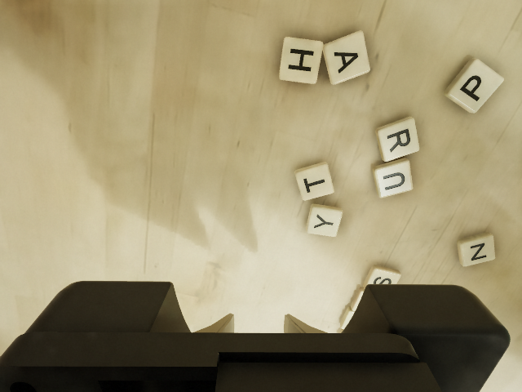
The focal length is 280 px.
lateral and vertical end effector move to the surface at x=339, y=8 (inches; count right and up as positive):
[1.5, 5.9]
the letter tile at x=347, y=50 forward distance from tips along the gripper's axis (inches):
1.7
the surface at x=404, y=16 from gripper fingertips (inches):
6.6
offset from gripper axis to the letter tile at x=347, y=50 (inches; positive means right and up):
[1.7, 5.2]
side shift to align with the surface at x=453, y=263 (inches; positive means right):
5.0
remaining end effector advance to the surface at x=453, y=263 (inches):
1.4
